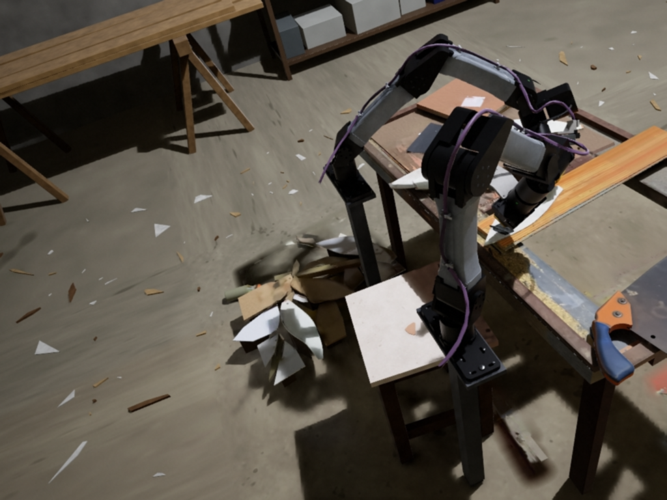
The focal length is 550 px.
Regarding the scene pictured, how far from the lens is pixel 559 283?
1133 mm

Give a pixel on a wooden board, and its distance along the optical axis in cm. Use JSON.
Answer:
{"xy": [646, 152], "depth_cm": 132.8}

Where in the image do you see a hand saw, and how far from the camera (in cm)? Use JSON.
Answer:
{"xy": [643, 308], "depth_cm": 102.2}

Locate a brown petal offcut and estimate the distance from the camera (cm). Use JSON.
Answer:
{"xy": [320, 291], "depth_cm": 200.9}

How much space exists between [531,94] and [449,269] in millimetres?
576

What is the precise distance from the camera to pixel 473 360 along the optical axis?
1.013 metres

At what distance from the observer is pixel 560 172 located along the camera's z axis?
1.058 metres

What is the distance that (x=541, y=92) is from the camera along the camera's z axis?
51.55 inches

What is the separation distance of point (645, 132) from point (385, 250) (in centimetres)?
94.9

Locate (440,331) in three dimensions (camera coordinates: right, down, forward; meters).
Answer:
(0.208, 0.157, 1.067)

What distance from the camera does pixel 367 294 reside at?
144.8 cm

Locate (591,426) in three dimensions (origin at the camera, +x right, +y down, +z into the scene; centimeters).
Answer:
(55.4, 37.9, 118.3)

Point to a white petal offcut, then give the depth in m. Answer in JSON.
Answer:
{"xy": [260, 322], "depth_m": 1.930}

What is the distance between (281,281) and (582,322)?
1200 millimetres

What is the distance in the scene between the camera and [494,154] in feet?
2.658

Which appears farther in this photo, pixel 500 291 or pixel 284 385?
pixel 284 385

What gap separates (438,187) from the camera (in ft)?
2.819

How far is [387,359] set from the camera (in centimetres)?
128.7

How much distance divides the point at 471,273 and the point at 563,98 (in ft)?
1.945

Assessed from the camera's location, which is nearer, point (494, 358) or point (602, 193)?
point (494, 358)

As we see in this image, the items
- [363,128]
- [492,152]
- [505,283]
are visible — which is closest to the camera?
[492,152]
